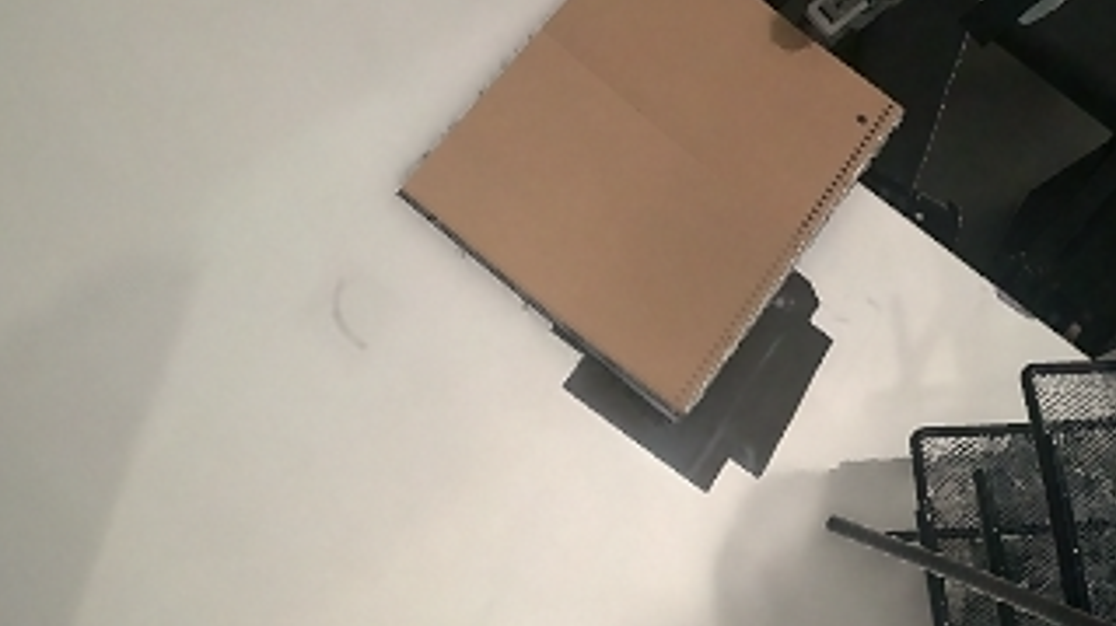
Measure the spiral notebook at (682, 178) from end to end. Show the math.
Physical size ~ 20.1 cm
Endpoints: (525, 47), (790, 268)
Size in the image = sqrt((790 - 525)**2 + (268 - 47)**2) = 345 px
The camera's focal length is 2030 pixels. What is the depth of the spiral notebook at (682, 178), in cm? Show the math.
Distance from the camera = focal length * physical size / size in the image = 2030 * 20.1 / 345 = 118.3 cm
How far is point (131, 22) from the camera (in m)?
1.104
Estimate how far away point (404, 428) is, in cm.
108.5
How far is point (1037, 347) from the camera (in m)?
1.257
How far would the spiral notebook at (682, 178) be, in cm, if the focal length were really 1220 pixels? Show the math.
Distance from the camera = focal length * physical size / size in the image = 1220 * 20.1 / 345 = 71.1 cm
